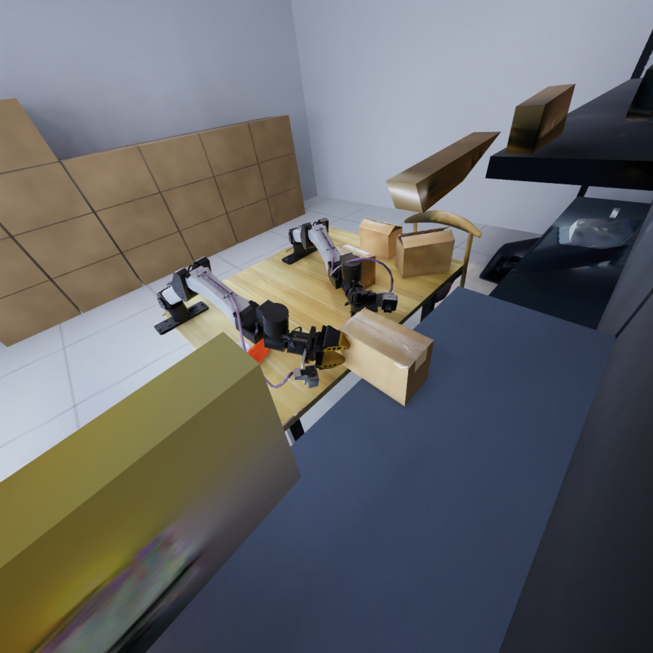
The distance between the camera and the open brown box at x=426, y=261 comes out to 103.9 centimeters.
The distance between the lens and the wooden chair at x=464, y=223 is 148.0 centimeters.
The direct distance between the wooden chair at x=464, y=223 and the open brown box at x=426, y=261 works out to 65.6 centimeters.
